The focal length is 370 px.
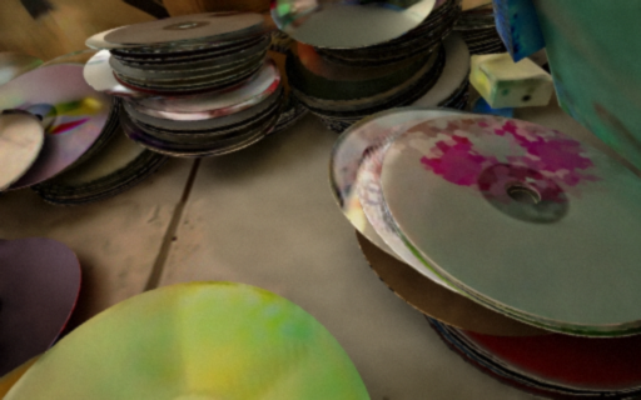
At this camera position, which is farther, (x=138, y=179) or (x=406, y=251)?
(x=138, y=179)

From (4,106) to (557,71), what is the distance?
0.391 m

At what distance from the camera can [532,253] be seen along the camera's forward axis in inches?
5.34

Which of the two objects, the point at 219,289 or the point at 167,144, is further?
the point at 167,144

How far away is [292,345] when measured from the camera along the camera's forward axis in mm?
127

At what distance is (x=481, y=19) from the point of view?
0.946ft

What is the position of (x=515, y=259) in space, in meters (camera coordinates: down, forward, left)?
(0.021, 0.133, -0.069)

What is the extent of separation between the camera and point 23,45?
1.277ft

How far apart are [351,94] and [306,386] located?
0.201m

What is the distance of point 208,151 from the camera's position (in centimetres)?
25.5

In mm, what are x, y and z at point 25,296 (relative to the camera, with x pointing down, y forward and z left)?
(54, 208, 164)

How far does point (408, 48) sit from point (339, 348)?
0.709ft

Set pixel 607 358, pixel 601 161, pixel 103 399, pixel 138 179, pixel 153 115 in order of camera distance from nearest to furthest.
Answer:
pixel 103 399 < pixel 607 358 < pixel 601 161 < pixel 153 115 < pixel 138 179

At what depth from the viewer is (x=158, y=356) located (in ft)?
0.406

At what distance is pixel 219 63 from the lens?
0.259 metres

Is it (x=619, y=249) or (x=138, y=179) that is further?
(x=138, y=179)

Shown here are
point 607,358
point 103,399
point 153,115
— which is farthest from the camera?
point 153,115

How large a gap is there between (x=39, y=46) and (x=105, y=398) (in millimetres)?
419

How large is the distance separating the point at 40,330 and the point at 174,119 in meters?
0.143

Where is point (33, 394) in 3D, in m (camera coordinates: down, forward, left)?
(0.060, 0.116, 0.089)

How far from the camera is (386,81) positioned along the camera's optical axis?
263 millimetres

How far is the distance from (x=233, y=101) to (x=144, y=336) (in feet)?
0.596

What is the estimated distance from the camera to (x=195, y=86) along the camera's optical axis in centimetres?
26.4
